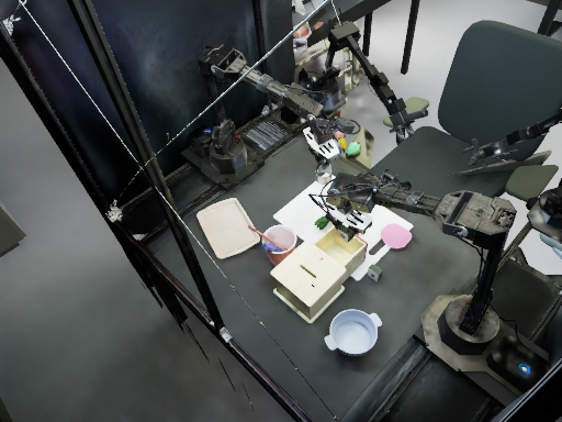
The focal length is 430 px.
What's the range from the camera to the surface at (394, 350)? Approx. 111.2 cm.
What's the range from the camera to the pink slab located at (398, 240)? Approx. 131.6 cm.
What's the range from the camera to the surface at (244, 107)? Approx. 171.7 cm.
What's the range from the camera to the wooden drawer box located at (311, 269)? Approx. 115.8 cm.
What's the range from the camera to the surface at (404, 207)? Approx. 88.7 cm.
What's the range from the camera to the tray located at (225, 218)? Approx. 143.4 cm.
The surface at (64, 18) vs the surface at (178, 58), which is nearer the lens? The surface at (64, 18).
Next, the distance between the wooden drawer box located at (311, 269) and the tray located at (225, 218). Approx. 40.8 cm.
